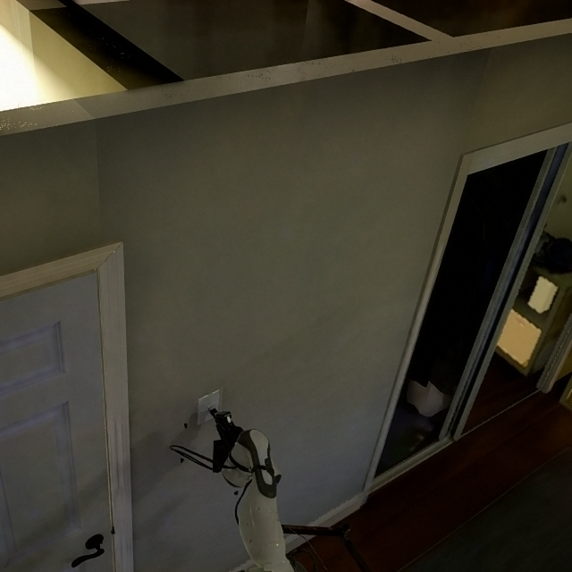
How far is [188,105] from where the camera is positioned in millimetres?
1654

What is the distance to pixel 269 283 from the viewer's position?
7.265 ft

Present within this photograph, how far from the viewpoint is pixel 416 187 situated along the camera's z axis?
2.421 m

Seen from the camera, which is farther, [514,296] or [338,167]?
[514,296]

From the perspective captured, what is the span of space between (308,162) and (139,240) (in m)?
0.547

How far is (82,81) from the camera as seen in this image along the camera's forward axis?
73.36 inches

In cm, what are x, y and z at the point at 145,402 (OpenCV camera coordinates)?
(-43.2, 35.8, 216.2)

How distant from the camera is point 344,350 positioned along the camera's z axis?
8.972 ft

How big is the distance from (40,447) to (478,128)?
1757mm

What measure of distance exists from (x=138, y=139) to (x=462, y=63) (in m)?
1.120

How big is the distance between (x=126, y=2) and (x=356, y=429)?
200.3 cm

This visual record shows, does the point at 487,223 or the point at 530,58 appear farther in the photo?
the point at 487,223

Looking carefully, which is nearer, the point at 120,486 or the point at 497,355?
the point at 120,486

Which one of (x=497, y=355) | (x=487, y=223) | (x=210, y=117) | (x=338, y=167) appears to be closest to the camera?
(x=210, y=117)

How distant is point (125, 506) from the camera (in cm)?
237.7

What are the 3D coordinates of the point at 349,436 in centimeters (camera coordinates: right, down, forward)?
(29.0, 68.3, 319.2)

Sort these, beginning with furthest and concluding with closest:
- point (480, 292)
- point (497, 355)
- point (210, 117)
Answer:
point (497, 355)
point (480, 292)
point (210, 117)

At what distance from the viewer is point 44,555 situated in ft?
7.463

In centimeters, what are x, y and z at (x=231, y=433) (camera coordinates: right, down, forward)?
(-17.3, 47.1, 225.4)

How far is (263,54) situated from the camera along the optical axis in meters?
2.637

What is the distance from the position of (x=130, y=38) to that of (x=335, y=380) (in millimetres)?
1475

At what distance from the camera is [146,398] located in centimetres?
215.2

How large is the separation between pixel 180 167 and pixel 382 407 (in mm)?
1850
